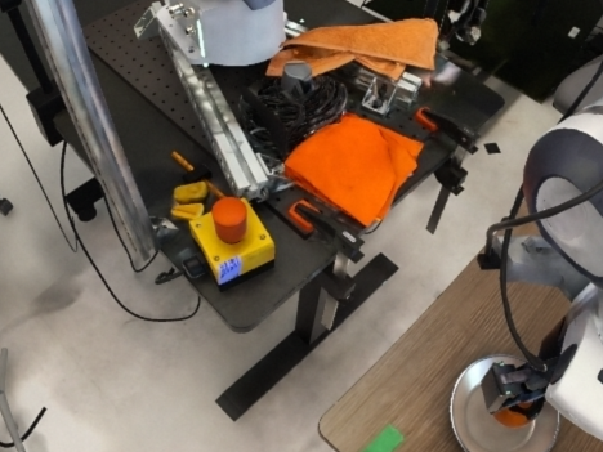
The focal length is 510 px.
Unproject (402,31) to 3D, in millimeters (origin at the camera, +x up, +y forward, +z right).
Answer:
(317, 781, 163)

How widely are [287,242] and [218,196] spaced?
113 mm

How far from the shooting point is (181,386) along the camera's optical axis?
1212mm

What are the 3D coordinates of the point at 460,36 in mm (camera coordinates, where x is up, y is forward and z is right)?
(348, 865, 290)

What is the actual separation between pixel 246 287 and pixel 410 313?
0.848 meters

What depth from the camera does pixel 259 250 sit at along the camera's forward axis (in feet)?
1.840

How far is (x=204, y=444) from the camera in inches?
44.71

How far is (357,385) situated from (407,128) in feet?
1.281

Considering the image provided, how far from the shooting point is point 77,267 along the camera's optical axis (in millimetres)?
1374

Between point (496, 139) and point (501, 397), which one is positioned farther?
point (496, 139)

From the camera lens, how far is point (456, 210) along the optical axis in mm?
1539

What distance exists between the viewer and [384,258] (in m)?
1.395

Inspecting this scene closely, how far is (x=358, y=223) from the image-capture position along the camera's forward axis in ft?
2.144

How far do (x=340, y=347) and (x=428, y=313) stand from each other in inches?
28.67

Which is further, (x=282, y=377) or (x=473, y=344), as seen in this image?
(x=282, y=377)

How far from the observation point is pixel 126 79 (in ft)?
2.523

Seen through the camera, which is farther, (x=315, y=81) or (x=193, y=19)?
(x=315, y=81)
